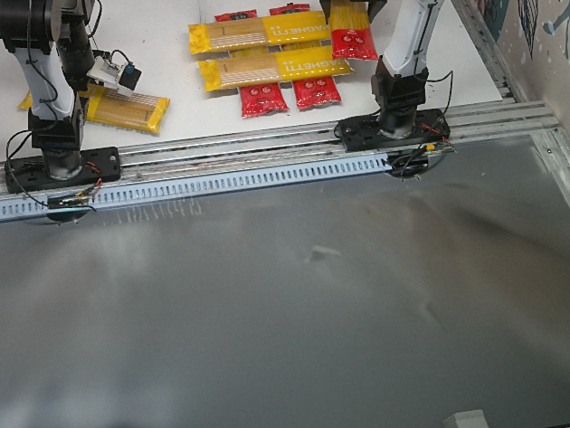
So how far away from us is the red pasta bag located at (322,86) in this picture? Roughly 173 centimeters from the viewpoint.
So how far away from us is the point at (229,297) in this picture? Roughly 145 centimeters from the viewpoint.
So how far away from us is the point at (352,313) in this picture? Roughly 145 centimeters from the viewpoint.
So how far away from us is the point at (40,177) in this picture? Roughly 155 centimeters from the viewpoint.
